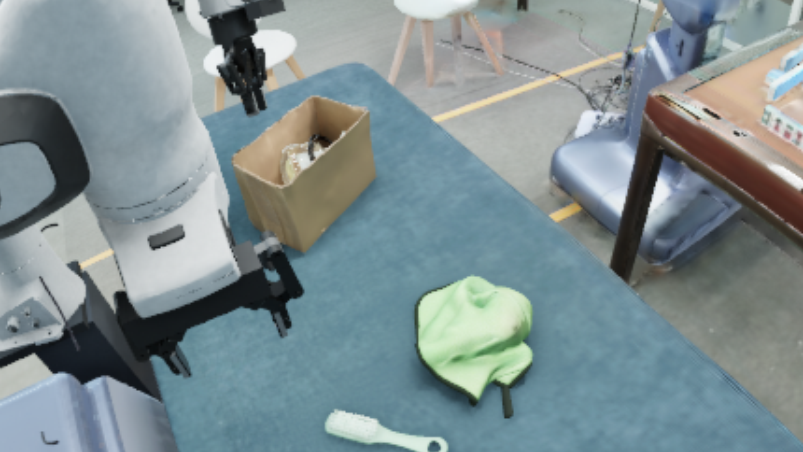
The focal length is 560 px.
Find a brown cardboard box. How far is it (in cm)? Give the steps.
Position in the image: (307, 211)
Endpoints: (251, 222), (365, 107)
Apparent span = sqrt((365 - 251)**2 + (222 - 107)**2) = 162 px
True span ~ 29.1 cm
Depth = focal length * true span / apparent span = 560 * 29.1 / 162 = 100.6 cm
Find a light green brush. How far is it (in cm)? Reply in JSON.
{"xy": [370, 432], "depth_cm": 67.1}
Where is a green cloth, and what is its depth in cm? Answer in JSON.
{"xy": [477, 325], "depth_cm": 72.5}
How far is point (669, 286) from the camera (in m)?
1.728
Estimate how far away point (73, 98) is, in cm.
23.2
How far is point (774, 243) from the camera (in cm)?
181.2
